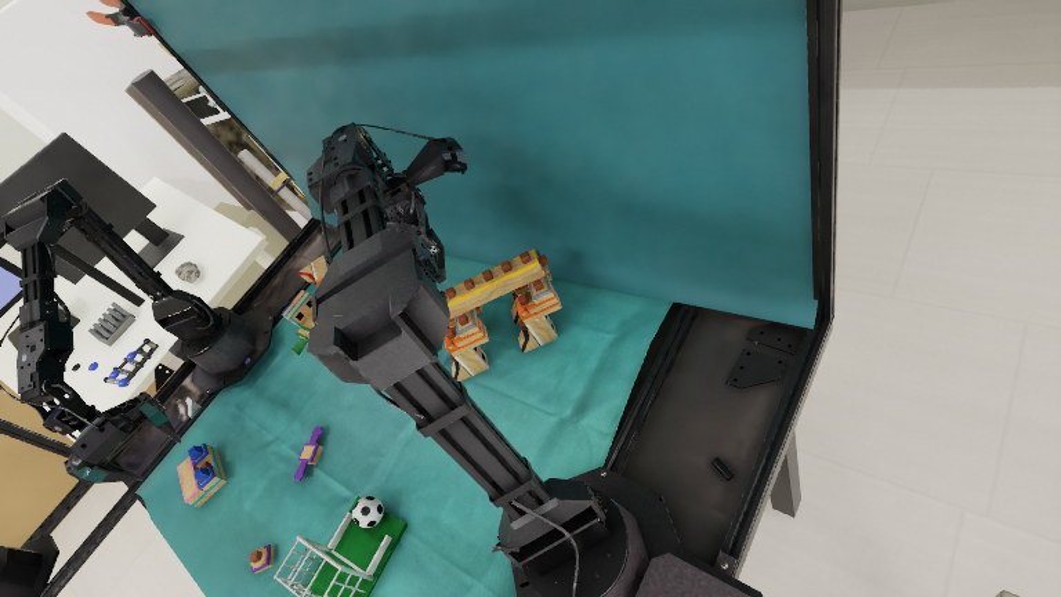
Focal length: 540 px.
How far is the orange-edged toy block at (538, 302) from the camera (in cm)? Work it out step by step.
True span ≈ 6.6 cm
Edges: (518, 311), (557, 295)
Apparent span = sqrt((557 - 518)^2 + (311 - 295)^2) = 42 px
Distance from the camera = focal length * true span / apparent span = 540 * 6.6 / 42 = 84.9 cm
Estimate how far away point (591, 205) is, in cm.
78.8
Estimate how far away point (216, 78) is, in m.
1.103
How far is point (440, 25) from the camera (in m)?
0.653
